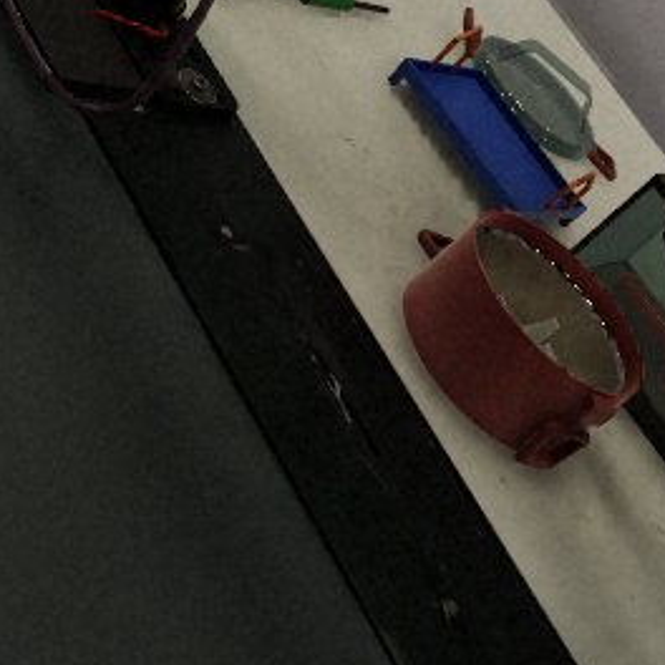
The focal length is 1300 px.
Operator: How far into the scene is the red round container at (517, 260), counting from the camera (centimeters)? No need to be exact. Number only.
Robot: 86
Operator: For the surface at (492, 399) and the blue tray at (454, 96), which is farther from the camera?
Robot: blue tray at (454, 96)
Operator: Is the distance from the camera to the surface at (44, 81) smaller than the distance from the camera to the surface at (39, 328)? Write 1 for yes and 0 for no.
Robot: 0
Operator: At what distance from the camera does the surface at (64, 13) appear (centimeters)? No need to be exact. Number only.
Robot: 75
Operator: distance from camera to the surface at (517, 651) (centimeters)? No need to be exact. Number only.
Robot: 67
Operator: Calculate the distance from the surface at (152, 641) to the red round container at (517, 260). Use centimeters. No need to be exact. Number only.
Robot: 43
Operator: How far is the surface at (152, 641) from where the picture was taken (centimeters)? No need to be exact. Number only.
Robot: 52
